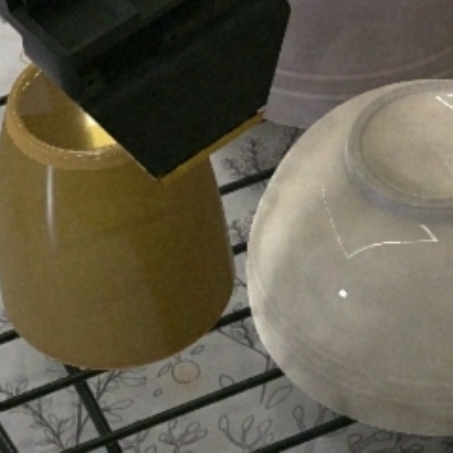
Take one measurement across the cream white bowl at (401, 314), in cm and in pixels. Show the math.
Real span ≈ 10.2 cm
Edges: (411, 81), (411, 433)
Apparent span = 433 - 81 = 352 px
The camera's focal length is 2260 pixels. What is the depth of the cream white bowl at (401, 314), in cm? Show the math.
Depth = focal length · real span / apparent span = 2260 · 10.2 / 352 = 65.5 cm
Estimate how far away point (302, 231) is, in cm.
65.3
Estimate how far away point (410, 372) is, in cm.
63.9
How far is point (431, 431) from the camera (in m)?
0.651
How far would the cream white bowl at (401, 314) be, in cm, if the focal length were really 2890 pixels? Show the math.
Depth = focal length · real span / apparent span = 2890 · 10.2 / 352 = 83.7 cm
